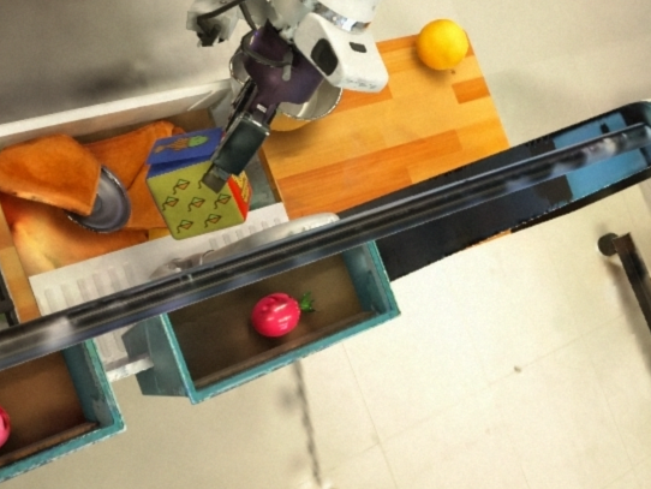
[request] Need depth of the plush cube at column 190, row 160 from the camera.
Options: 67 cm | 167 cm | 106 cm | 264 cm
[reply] 106 cm
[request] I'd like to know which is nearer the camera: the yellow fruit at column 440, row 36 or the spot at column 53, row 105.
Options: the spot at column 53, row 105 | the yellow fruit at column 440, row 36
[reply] the yellow fruit at column 440, row 36
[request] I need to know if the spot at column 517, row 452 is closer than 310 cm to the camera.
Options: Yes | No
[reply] Yes
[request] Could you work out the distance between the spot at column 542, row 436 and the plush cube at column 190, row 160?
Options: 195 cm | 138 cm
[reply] 138 cm
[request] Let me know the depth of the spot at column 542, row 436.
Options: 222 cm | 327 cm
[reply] 222 cm
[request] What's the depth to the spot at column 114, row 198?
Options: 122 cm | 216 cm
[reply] 122 cm
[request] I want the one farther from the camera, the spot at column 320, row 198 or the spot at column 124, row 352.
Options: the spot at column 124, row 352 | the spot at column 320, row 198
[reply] the spot at column 320, row 198
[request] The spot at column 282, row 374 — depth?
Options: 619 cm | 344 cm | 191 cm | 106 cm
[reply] 191 cm
